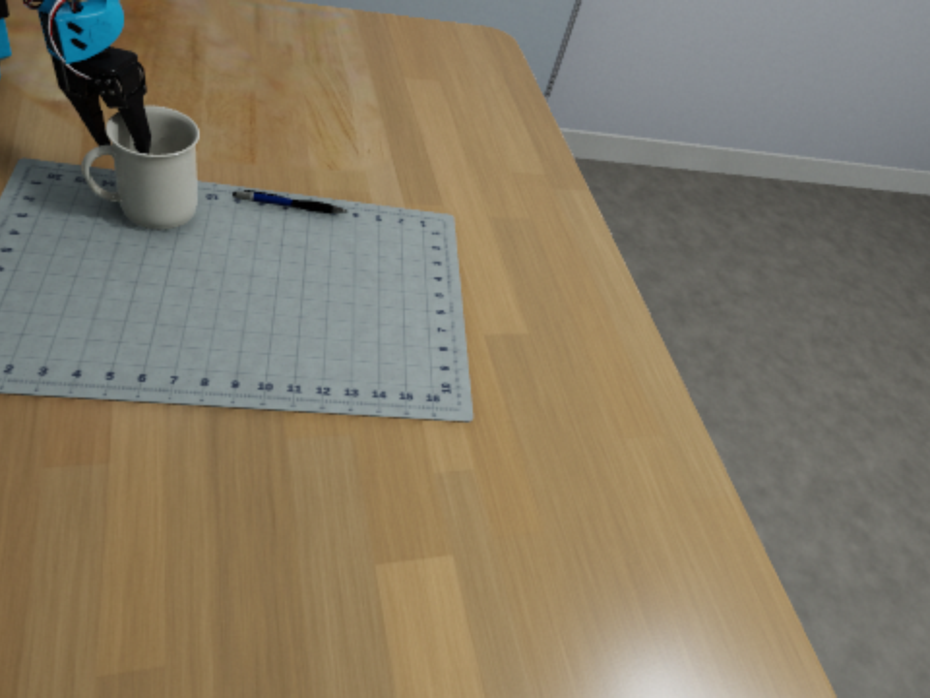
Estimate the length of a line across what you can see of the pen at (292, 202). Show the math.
Real size ≈ 12.2 cm
Edge pixels: (232, 192), (346, 212)
Apparent size = √((346 − 232)² + (212 − 192)²) = 116 px
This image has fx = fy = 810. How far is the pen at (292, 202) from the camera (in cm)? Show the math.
Depth = focal length × real size ÷ apparent size = 810 × 12.2 ÷ 116 = 85.2 cm
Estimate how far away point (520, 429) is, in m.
0.775
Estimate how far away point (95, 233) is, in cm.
79.3
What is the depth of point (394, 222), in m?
0.923
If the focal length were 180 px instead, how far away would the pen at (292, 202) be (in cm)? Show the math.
Depth = focal length × real size ÷ apparent size = 180 × 12.2 ÷ 116 = 18.9 cm
